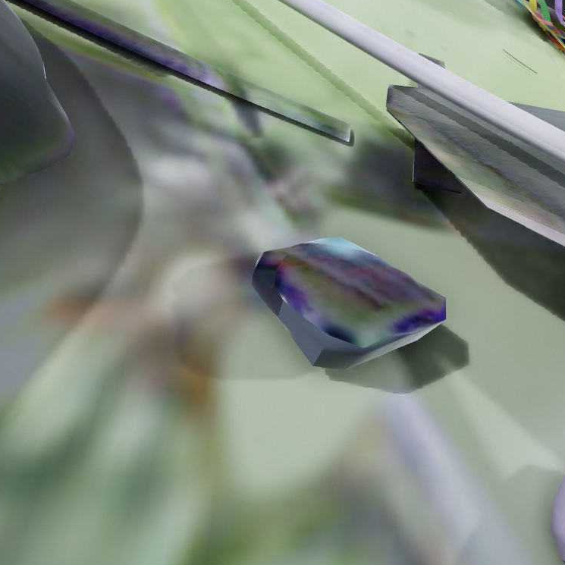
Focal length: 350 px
Q: Is the long thin strip seen at column 89, row 17 less than 200 mm away from where the picture was taken? Yes or no?
A: Yes
Q: How far off is point column 215, row 332 from whoever took this picture? (Unit: mm)
A: Approximately 73 mm.
Q: Which sits closer to the camera, the small faceted chunk seen at column 331, row 315 or the long thin white stick seen at column 550, row 139, in this frame?
A: The small faceted chunk, it seems.
Q: What is the Euclidean distance between the long thin white stick seen at column 550, row 139 and the long thin strip seen at column 89, row 17? (Unit: mm)
A: approx 139 mm
Q: Compared with point column 364, row 83, is point column 258, row 427 closer to the camera? Yes or no?
A: Yes
Q: Roughly how far is the small faceted chunk seen at column 331, row 315 from point column 215, row 332 in the actual scene? (Unit: mm)
A: I'd say 25 mm.
Q: Distance, point column 154, row 406 to point column 358, row 527? (Unit: mm)
A: About 42 mm, straight-line.
